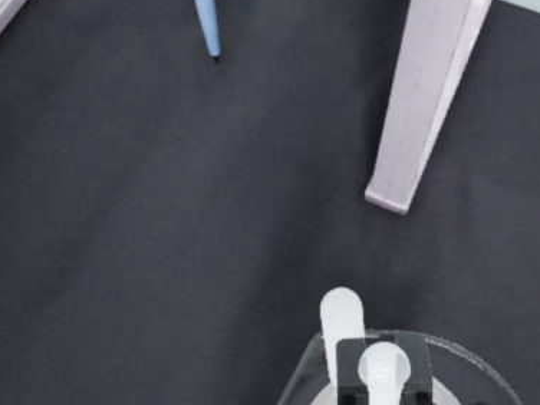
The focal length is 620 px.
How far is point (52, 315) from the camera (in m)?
0.33
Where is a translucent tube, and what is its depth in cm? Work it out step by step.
Location: (382, 381)
Edges: (359, 373), (410, 373)
Size in the image = 410 - 359 = 51 px
True size ~ 1.3 cm
Depth = focal length * true size / size in the image = 620 * 1.3 / 51 = 15.8 cm
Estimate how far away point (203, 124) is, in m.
0.37
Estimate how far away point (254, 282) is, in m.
0.33
